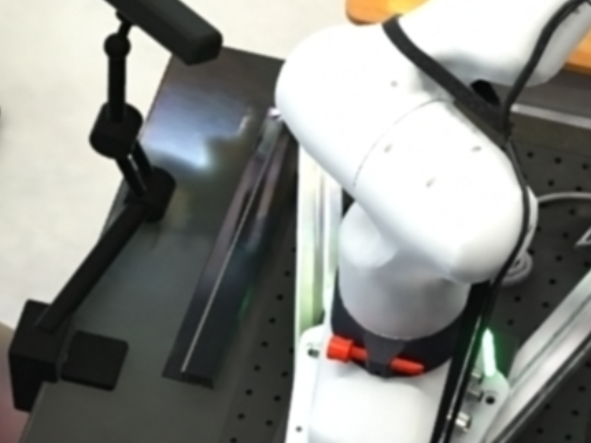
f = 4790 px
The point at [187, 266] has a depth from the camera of 4.26 m.
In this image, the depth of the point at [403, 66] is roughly 3.79 m.
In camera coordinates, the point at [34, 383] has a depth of 4.21 m.
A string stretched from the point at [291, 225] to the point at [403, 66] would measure 0.50 m.
